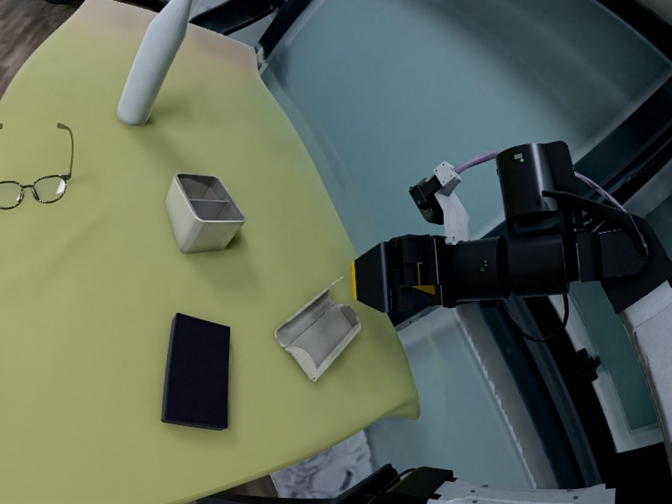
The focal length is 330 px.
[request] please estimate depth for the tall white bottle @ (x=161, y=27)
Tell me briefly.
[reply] Maybe 404 mm.
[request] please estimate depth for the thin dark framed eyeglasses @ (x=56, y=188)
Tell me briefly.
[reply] Maybe 361 mm.
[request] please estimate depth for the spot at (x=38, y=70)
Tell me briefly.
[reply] Maybe 420 mm.
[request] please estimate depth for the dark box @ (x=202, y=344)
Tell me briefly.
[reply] Maybe 385 mm.
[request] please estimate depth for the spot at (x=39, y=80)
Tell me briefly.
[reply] Maybe 415 mm.
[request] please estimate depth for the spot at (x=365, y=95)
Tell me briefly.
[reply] Maybe 1219 mm.
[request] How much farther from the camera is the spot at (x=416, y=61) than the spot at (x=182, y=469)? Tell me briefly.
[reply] Just about 754 mm.
